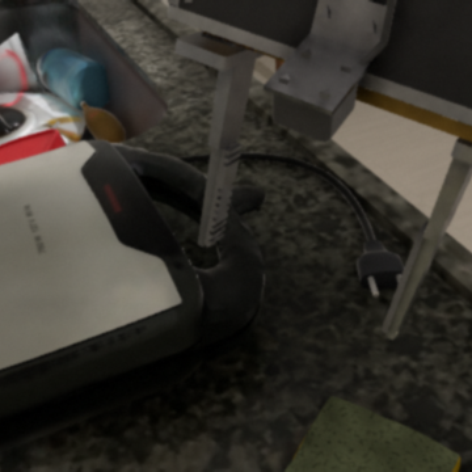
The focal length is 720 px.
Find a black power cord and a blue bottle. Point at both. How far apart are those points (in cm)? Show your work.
Black power cord: at (380, 268), depth ≈ 48.4 cm
Blue bottle: at (91, 87), depth ≈ 93.0 cm
Offset across the image ≈ 34.5 cm
Depth offset = 93.0 − 48.4 = 44.6 cm
Total distance = √(offset across the image² + depth offset²) = √(34.5² + 44.6²) = 56.4 cm
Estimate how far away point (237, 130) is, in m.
0.337
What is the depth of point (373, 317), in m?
0.471
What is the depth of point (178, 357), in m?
0.409
